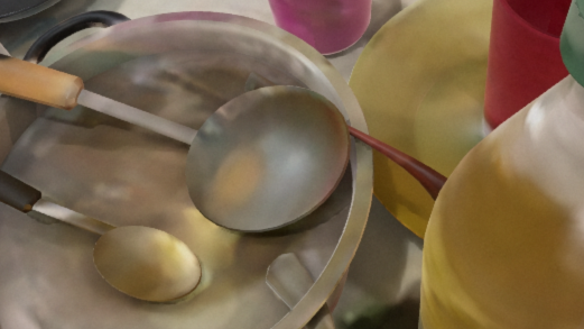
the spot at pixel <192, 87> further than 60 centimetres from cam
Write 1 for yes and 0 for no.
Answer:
0
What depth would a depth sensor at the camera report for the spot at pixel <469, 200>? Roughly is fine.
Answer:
17 centimetres
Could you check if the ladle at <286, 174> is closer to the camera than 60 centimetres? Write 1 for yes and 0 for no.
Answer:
1
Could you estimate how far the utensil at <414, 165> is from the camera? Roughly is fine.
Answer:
26 centimetres
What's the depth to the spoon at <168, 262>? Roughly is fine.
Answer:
29 centimetres
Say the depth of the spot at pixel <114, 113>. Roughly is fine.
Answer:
32 centimetres
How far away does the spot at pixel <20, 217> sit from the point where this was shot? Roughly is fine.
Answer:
32 centimetres
